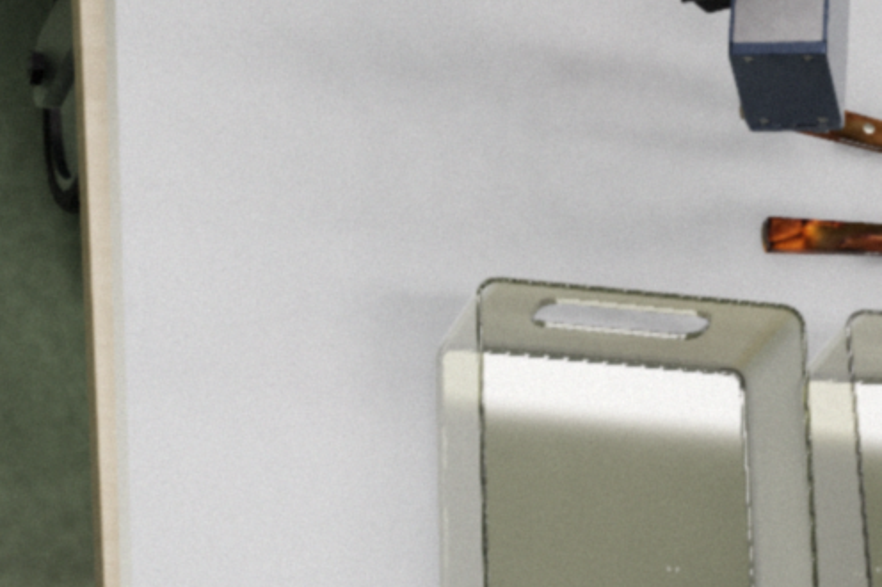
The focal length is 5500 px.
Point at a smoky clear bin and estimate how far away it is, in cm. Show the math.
Pixel: (635, 562)
Endpoints: (437, 550), (817, 541)
Size in the image = sqrt((817 - 437)^2 + (550 - 541)^2) = 380 px
Real size ≈ 16.9 cm
Depth = focal length * real size / size in the image = 5500 * 16.9 / 380 = 244.6 cm
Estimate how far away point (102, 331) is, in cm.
250.3
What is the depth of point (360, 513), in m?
2.48
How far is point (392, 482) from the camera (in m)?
2.48
